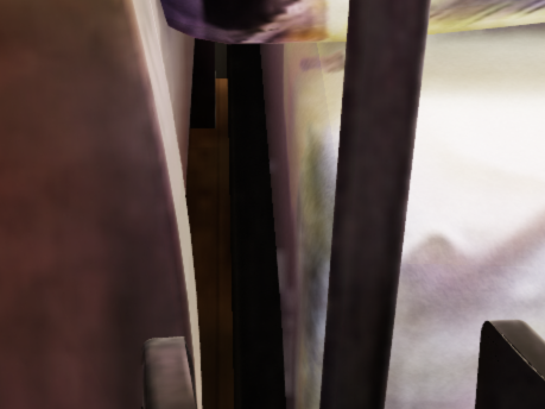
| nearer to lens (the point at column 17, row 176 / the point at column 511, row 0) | The point at column 17, row 176. |
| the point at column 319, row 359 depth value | 47.7 centimeters. |
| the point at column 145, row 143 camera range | 34.1 centimeters. |
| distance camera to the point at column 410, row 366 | 44.9 centimeters. |
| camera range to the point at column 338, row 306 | 14.7 centimeters. |
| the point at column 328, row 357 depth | 15.3 centimeters. |
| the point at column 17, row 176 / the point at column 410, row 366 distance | 19.6 centimeters. |
